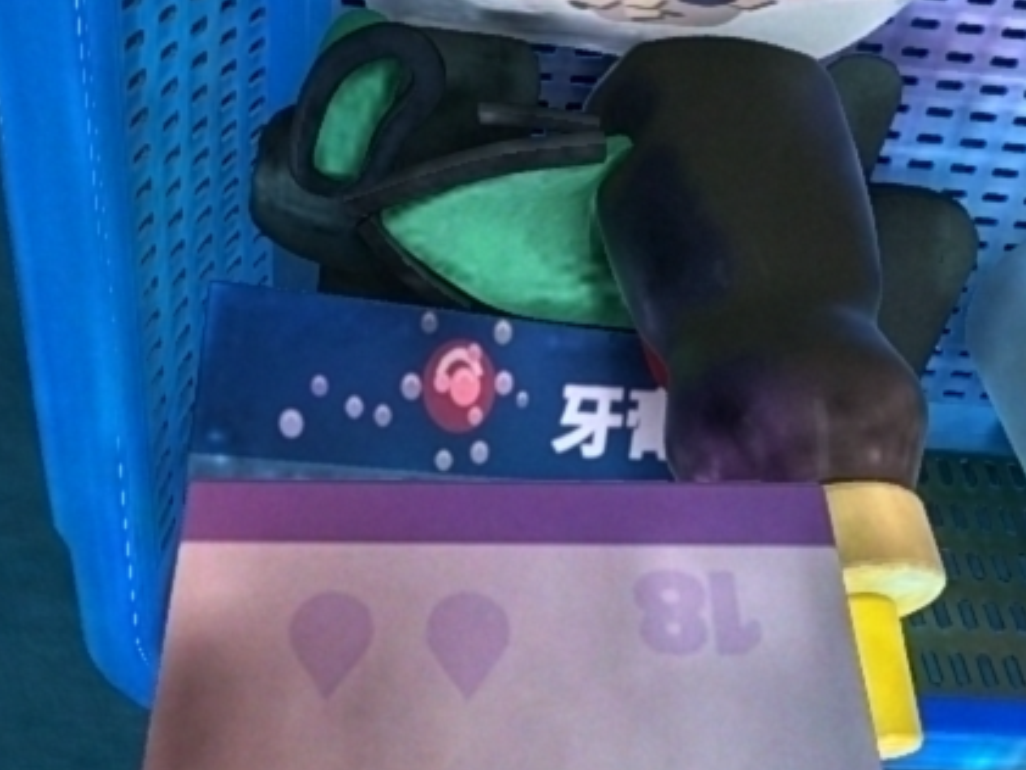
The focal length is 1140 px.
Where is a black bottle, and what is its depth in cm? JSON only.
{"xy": [746, 188], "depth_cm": 23.8}
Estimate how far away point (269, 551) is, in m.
0.113
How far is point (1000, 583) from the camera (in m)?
0.329
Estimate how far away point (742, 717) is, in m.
0.104
